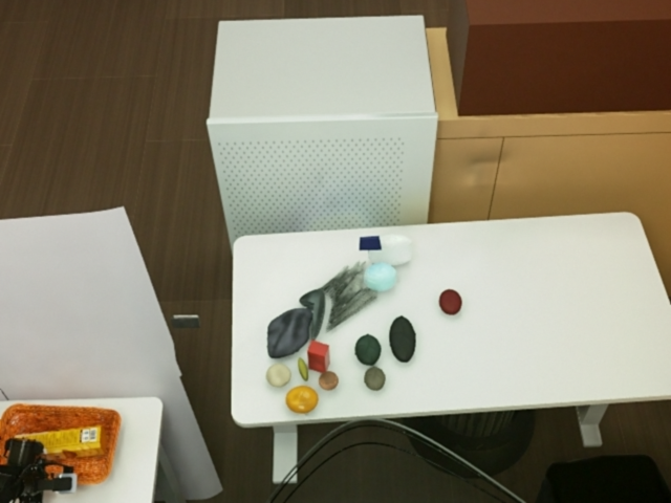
From where this photo was taken, how far away is the pale turquoise blob at (381, 281)? Report lengths in metres. Digits only. 2.32
Give me the range from the camera to the dark grey cloth at (298, 323). Report lengths in metres. Digits only. 2.27
What is the depth value of the spot at (127, 499)? Report lengths in metres. Digits only. 2.03
Determine whether the spot at (641, 191) or the red box at (322, 358) is closer to the camera. red box at (322, 358)
